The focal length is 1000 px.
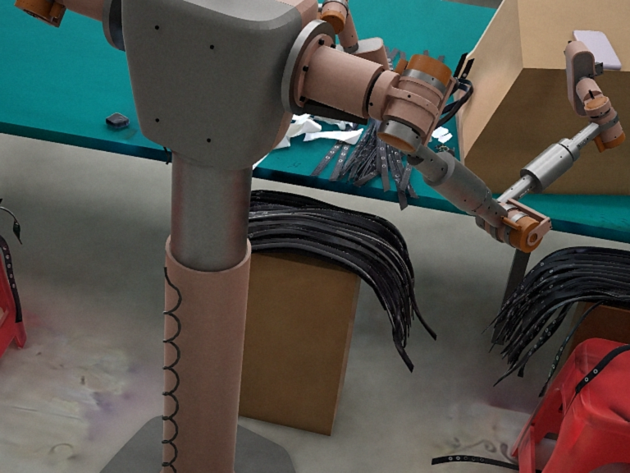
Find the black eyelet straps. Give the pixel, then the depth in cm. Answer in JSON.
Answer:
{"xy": [9, 264], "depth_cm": 256.1}

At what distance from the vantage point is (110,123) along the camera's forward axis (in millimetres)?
2564

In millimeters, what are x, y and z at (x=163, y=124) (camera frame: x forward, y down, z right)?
(1797, -202, -273)

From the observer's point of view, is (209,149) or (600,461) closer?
(209,149)

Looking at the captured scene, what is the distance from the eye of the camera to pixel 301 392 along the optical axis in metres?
2.677

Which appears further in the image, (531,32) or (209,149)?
(531,32)

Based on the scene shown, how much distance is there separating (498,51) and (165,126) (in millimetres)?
1103

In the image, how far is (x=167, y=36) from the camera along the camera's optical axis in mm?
1684

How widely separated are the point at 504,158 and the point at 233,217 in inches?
32.65

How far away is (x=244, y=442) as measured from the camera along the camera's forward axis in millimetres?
2679

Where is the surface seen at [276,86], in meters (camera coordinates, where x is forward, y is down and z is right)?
(1.691, -0.254, -0.065)

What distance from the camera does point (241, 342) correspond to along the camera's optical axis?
86.16 inches

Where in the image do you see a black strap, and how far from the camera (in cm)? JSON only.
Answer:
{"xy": [362, 250], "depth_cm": 237.1}

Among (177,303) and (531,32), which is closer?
(177,303)

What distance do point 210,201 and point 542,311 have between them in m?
0.966

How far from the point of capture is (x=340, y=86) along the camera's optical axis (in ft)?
5.393

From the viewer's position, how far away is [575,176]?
99.09 inches

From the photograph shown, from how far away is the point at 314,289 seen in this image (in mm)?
2453

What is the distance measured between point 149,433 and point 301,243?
72.6 centimetres
